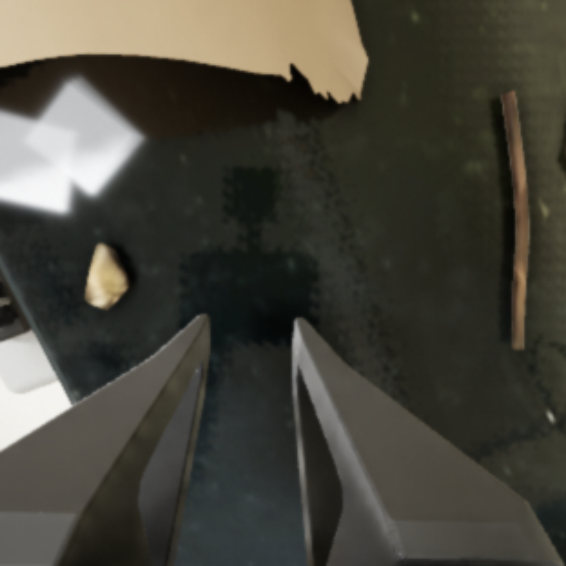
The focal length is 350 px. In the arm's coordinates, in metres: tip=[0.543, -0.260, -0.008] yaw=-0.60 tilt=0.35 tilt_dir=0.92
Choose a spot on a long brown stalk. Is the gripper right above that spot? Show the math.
Long brown stalk: at (523, 222)
Where the gripper would land: (252, 303)
Error right in the image ≈ 0.107 m
Error up in the image ≈ 0.039 m
Image right, in the arm's axes = (cos(yaw), sin(yaw)) = (cos(-0.60), sin(-0.60)) = (0.825, -0.565)
Image up, in the arm's axes = (-sin(yaw), cos(yaw)) = (0.565, 0.825)
Move = error right × image right + error up × image up = 0.107 × (0.825, -0.565) + 0.039 × (0.565, 0.825) = (0.110, -0.028) m
Goal = tip + move = (0.543, -0.260) + (0.110, -0.028) = (0.653, -0.288) m
Length of the move = √(0.110² + (-0.028)²) = 0.114 m
Lined up (within 0.02 m)? 0.114 ≥ 0.02, so no
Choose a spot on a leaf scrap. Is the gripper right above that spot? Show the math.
Leaf scrap: at (102, 285)
Where the gripper would land: (252, 303)
Error right in the image ≈ -0.058 m
Error up in the image ≈ 0.007 m
Image right, in the arm's axes = (cos(yaw), sin(yaw)) = (cos(-0.60), sin(-0.60)) = (0.825, -0.565)
Image up, in the arm's axes = (-sin(yaw), cos(yaw)) = (0.565, 0.825)
Move = error right × image right + error up × image up = -0.058 × (0.825, -0.565) + 0.007 × (0.565, 0.825) = (-0.044, 0.039) m
Goal = tip + move = (0.543, -0.260) + (-0.044, 0.039) = (0.499, -0.221) m
Length of the move = √((-0.044)² + 0.039²) = 0.059 m
Lined up (within 0.02 m)? 0.059 ≥ 0.02, so no
